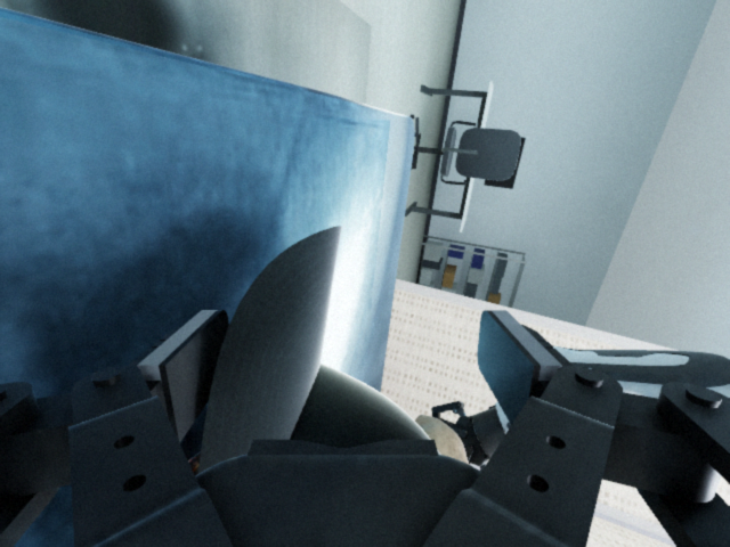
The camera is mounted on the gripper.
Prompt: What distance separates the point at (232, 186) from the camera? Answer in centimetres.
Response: The point at (232, 186) sits about 16.7 cm away.

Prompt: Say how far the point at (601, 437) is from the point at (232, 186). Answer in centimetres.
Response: They're about 16.6 cm apart.

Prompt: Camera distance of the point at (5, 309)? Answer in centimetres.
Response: The point at (5, 309) sits about 9.3 cm away.

